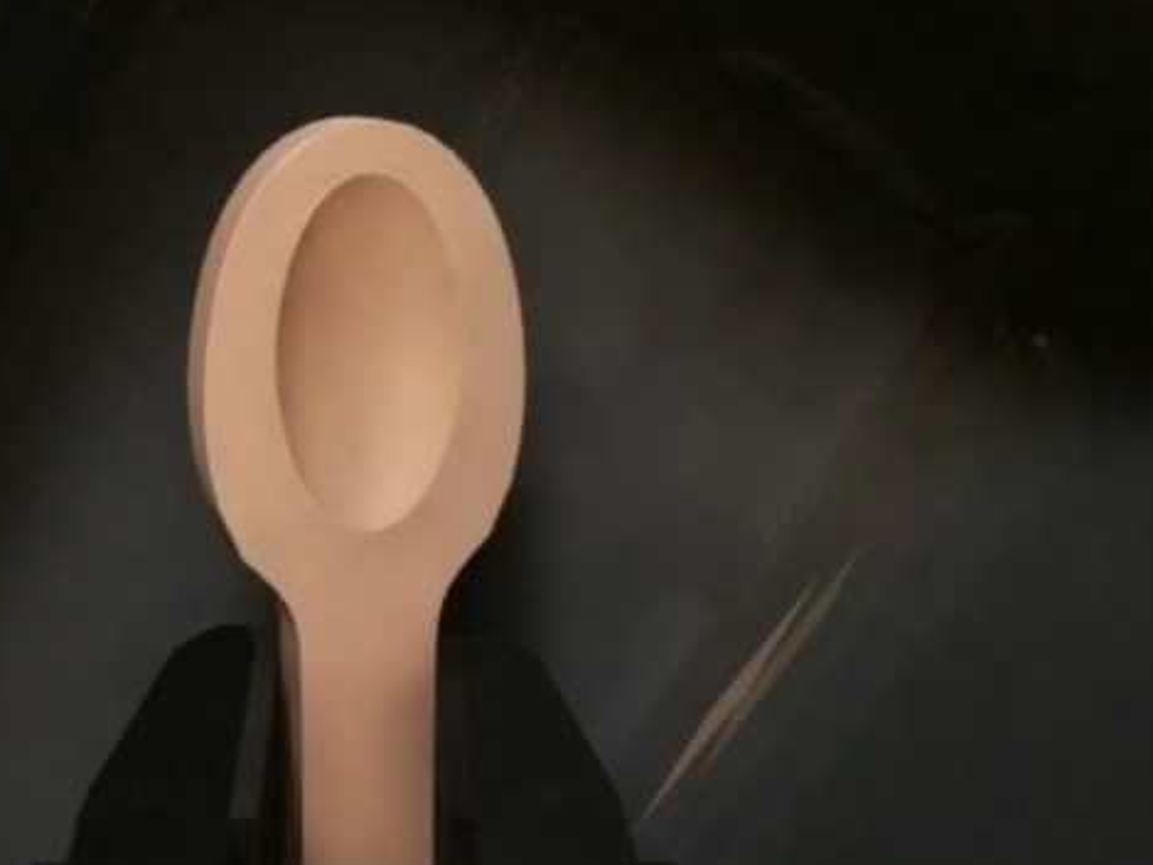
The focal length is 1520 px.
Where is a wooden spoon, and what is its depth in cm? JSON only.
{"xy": [342, 325], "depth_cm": 16.0}
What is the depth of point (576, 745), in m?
0.15
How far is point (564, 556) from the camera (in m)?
0.21
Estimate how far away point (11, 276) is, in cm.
20.0
